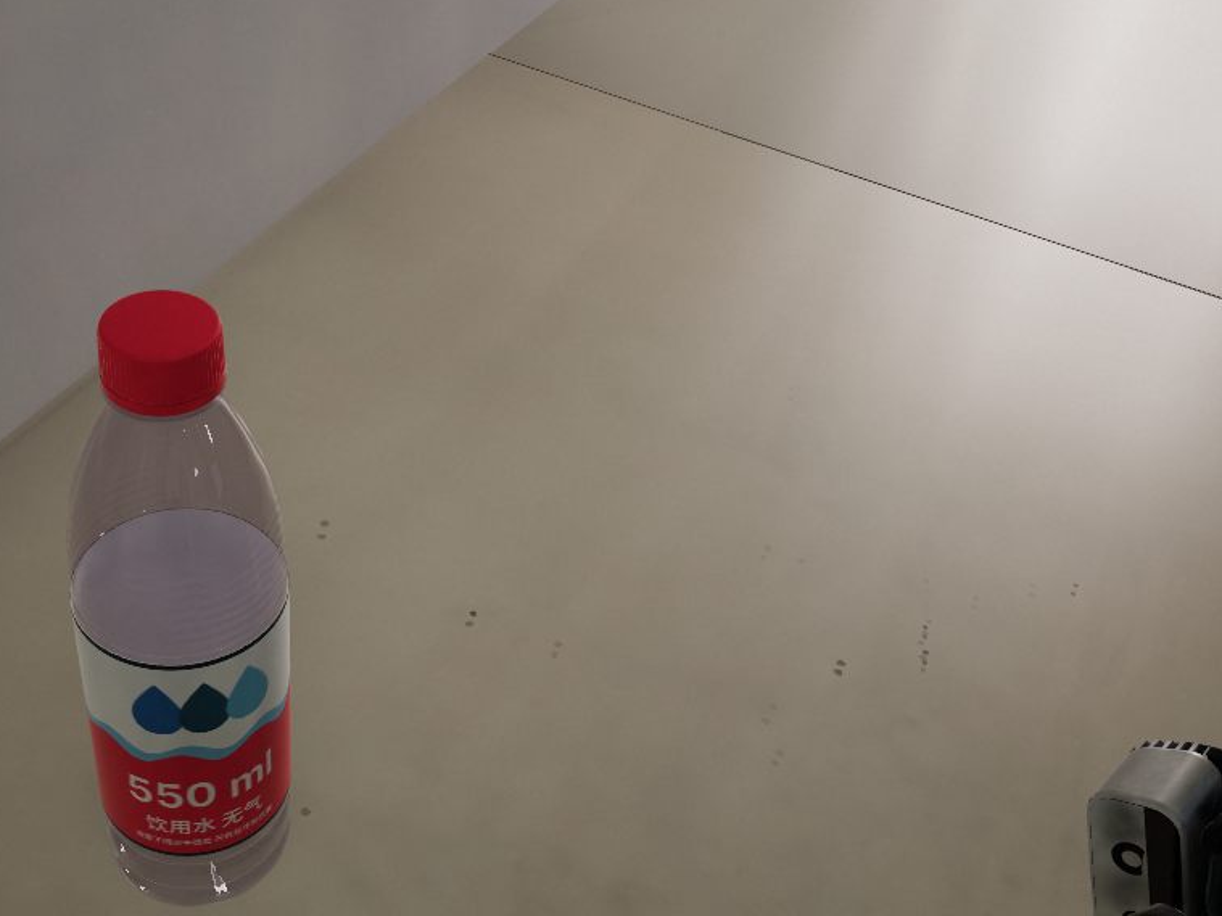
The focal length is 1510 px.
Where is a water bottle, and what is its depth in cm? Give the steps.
Pixel: (156, 506)
Edge pixels: (77, 649), (289, 636)
Apparent size = √((289 - 77)² + (649 - 636)²) = 212 px
Actual size ≈ 6.0 cm
Depth = focal length × actual size / apparent size = 1510 × 6.0 / 212 = 42.7 cm
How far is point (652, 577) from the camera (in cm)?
65.2
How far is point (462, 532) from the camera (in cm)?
66.0
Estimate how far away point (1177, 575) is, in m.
0.69
